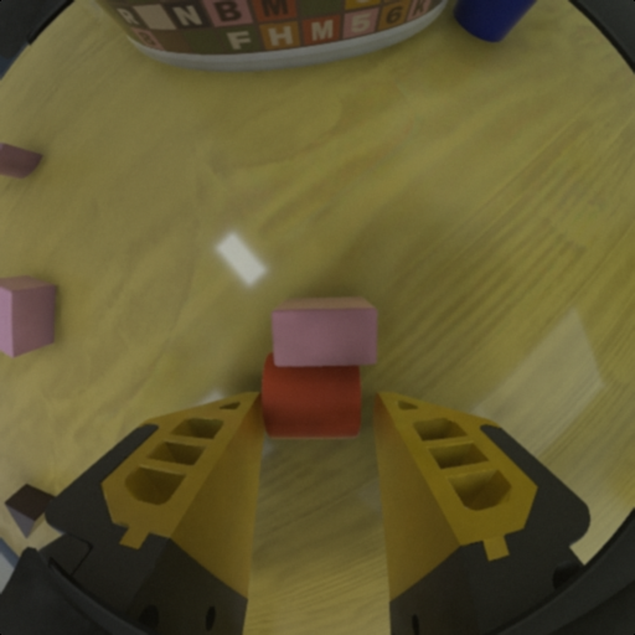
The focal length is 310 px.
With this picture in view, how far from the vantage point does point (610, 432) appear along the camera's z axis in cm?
11.8

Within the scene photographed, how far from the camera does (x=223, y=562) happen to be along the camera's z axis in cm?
5.0

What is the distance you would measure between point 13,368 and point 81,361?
0.070 meters

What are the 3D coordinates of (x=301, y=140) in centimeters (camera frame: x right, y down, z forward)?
(-0.6, -6.3, 9.8)

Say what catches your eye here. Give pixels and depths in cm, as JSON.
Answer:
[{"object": "pink half circle block", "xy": [16, 156], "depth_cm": 8.1}, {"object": "dark brown triangle block", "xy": [36, 501], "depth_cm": 12.1}, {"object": "small pink block", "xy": [341, 329], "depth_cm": 8.0}]

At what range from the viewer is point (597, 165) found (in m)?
0.094

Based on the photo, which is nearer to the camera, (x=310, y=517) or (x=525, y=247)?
(x=525, y=247)

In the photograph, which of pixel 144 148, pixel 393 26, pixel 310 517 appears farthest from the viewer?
pixel 310 517

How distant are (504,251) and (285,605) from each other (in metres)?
0.243

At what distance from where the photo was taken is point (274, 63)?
8.8 centimetres

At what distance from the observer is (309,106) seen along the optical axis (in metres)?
0.095

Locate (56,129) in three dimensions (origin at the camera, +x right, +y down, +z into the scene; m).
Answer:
(-0.131, -0.095, 0.095)

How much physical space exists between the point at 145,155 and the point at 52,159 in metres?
0.063

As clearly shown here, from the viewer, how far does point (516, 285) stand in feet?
0.346

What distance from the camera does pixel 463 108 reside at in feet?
0.307

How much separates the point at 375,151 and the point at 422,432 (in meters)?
0.093

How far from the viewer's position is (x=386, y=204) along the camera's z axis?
102mm

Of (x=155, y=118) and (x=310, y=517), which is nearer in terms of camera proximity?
(x=155, y=118)
